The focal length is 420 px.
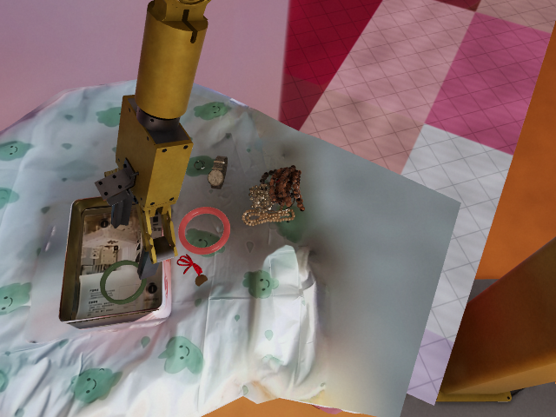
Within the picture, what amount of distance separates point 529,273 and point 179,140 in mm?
571

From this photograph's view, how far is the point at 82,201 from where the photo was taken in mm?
688

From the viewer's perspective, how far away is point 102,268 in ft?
2.196

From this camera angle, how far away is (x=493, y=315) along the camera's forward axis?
2.535 feet

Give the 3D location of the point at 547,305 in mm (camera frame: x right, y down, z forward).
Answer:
(392, 141, 611)

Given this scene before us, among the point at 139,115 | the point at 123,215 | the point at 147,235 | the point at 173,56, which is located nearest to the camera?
the point at 173,56

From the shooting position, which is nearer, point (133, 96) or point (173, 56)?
point (173, 56)

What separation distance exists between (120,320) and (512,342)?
2.084 feet

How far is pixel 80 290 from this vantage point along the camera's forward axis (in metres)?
0.653

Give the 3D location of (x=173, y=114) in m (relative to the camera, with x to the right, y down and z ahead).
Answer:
(-0.099, -0.089, 0.398)

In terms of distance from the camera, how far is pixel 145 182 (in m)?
0.438

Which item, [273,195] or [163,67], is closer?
[163,67]

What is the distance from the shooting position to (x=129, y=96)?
43.4 centimetres

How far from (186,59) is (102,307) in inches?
17.21

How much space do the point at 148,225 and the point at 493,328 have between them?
0.651 m

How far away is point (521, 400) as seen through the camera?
1.051 m

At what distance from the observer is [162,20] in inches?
13.20
